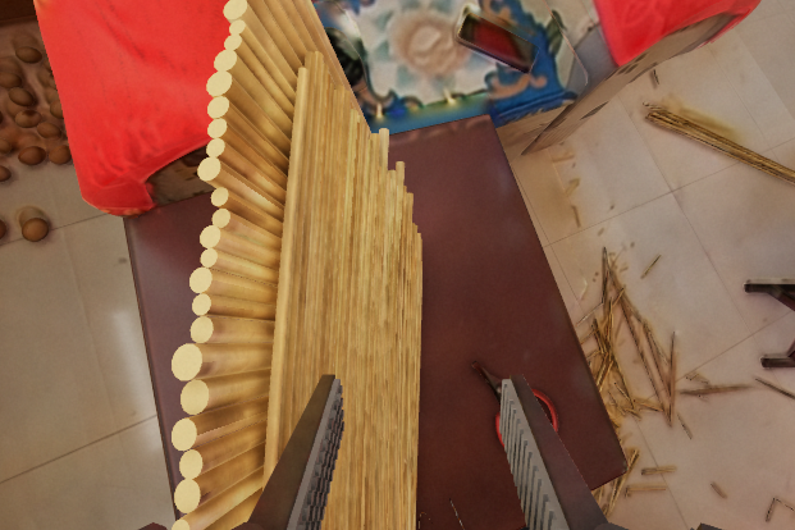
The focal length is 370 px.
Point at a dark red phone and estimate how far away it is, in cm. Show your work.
Location: (521, 51)
Edges: (460, 25), (534, 62)
Span in pixels = √((534 - 460)² + (62 - 25)²) = 83 px
Actual span ≈ 16.4 cm
Distance = focal length · actual span / span in pixels = 370 · 16.4 / 83 = 73.1 cm
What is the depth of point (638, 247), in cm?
116.6
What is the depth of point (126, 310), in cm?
88.0
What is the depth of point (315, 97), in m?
0.24
